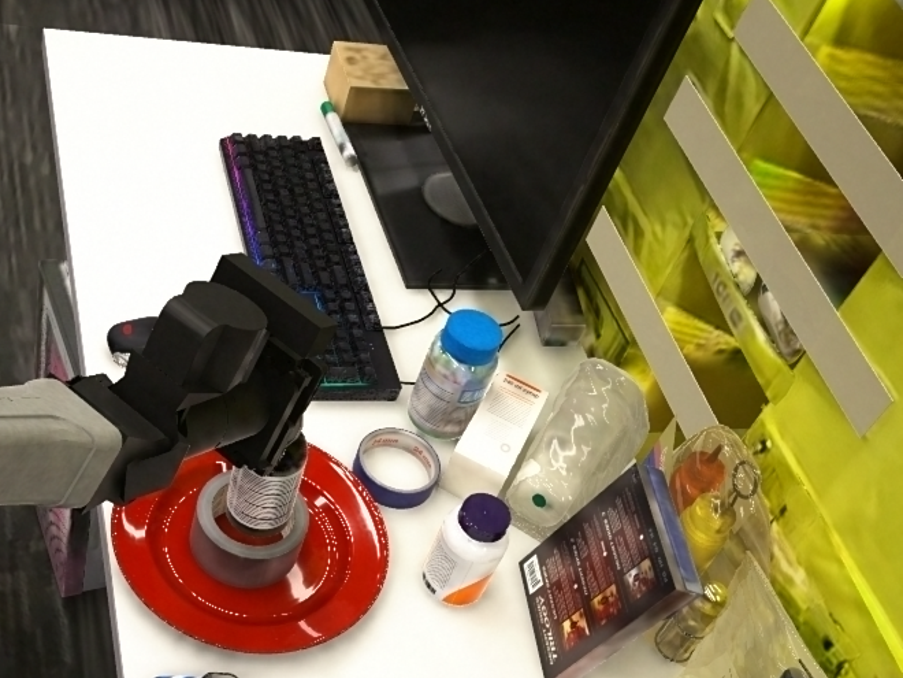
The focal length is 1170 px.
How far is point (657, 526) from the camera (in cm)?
101.7
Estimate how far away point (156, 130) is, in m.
1.476
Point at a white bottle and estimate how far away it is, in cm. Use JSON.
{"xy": [453, 554], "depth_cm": 106.3}
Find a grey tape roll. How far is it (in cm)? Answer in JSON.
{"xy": [234, 558], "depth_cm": 103.3}
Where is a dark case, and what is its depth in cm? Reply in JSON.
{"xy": [609, 601], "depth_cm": 104.1}
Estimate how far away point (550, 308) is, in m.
1.382
